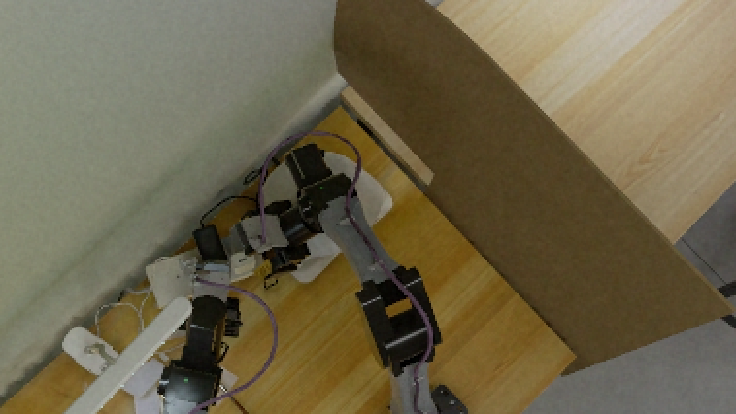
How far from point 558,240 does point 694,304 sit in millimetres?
272

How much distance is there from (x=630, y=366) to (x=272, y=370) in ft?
3.720

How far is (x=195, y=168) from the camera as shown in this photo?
1.750 meters

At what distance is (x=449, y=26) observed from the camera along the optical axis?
1469 millimetres

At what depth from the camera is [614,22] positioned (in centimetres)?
216.1

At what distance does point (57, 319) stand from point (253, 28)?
648 millimetres

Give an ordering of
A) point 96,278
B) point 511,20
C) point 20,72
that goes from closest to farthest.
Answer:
1. point 20,72
2. point 96,278
3. point 511,20

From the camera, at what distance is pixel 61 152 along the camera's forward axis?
49.85 inches

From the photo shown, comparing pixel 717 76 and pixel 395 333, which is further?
pixel 717 76

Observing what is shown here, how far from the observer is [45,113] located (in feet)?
3.771

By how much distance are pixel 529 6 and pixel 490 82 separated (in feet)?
2.282

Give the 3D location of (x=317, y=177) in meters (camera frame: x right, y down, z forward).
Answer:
(-0.077, -0.044, 1.796)

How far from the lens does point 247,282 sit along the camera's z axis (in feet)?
6.531

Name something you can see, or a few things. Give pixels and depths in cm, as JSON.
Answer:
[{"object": "black power adapter", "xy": [204, 245], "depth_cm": 193.3}, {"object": "white desk lamp", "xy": [101, 362], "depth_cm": 189.8}]

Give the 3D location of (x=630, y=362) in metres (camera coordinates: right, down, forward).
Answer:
(0.620, 0.368, 2.781)

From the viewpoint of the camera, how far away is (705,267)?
285.3 centimetres

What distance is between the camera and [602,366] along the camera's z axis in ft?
9.096

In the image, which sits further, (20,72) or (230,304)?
(230,304)
